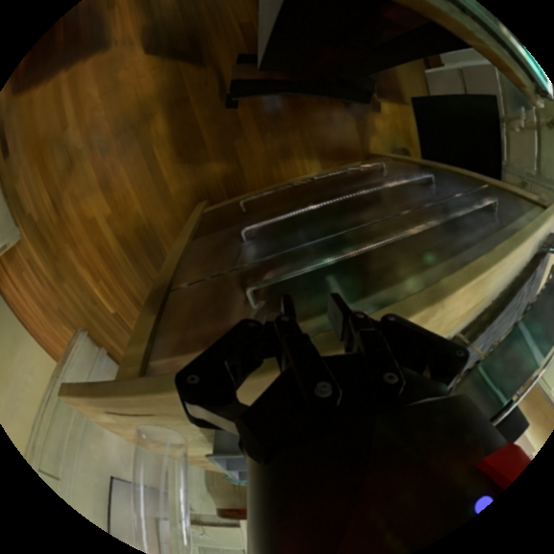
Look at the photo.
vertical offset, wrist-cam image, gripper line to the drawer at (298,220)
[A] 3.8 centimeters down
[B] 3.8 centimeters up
B
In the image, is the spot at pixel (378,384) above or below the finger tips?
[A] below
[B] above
A
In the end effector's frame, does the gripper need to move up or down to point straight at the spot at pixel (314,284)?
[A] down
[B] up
A
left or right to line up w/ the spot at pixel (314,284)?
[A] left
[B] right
B
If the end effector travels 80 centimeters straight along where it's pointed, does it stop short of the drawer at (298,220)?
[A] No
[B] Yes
A
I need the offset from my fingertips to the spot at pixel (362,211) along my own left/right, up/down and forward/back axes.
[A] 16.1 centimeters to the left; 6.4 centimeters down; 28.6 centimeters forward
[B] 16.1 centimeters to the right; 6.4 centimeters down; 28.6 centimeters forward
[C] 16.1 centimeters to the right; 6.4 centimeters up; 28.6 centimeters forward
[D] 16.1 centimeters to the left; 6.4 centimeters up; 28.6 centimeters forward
C
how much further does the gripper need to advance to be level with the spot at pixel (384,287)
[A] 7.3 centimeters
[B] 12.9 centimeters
A
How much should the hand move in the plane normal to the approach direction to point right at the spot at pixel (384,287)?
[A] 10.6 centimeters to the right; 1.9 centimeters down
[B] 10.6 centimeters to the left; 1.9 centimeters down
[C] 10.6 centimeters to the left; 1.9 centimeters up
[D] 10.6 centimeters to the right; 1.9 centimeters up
A
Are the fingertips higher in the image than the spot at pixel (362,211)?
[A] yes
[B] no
B
